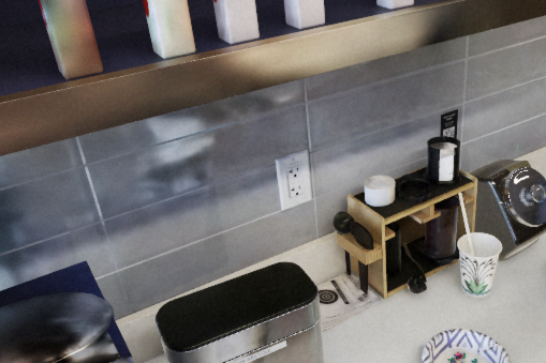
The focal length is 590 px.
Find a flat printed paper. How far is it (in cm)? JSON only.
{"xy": [336, 320], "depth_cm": 116.9}
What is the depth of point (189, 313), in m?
0.890
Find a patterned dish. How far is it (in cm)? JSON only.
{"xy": [447, 344], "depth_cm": 107.6}
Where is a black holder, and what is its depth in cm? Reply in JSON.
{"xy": [447, 153], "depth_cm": 119.8}
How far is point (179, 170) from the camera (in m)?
1.003
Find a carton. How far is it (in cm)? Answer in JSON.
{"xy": [73, 39], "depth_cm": 54.7}
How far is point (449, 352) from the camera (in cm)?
107.8
